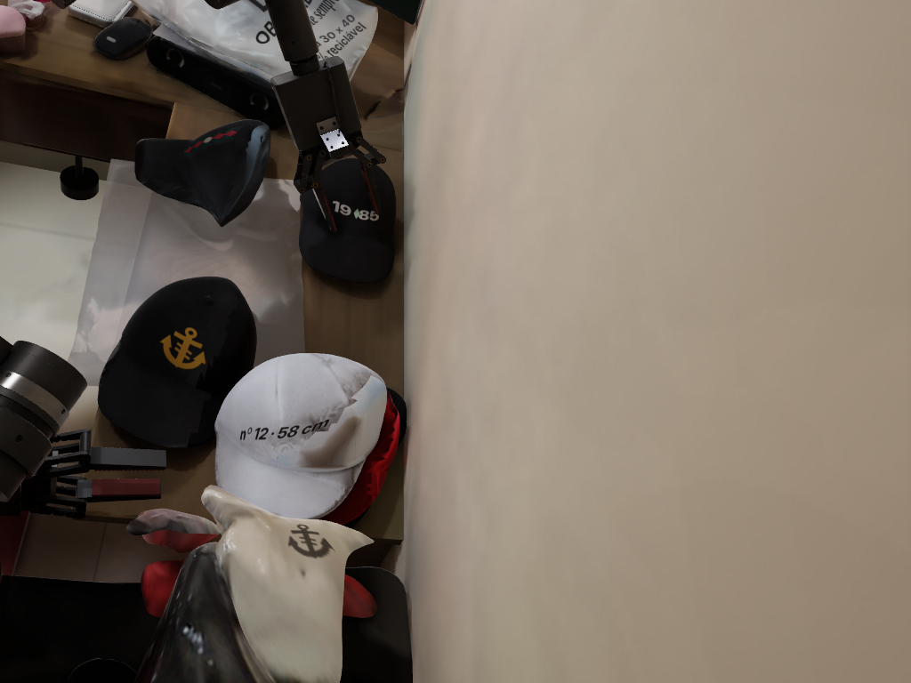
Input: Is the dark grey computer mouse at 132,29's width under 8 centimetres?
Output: Yes.
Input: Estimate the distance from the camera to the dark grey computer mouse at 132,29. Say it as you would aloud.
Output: One hundred forty-six centimetres.
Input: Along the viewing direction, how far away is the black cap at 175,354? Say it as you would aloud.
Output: One hundred six centimetres.
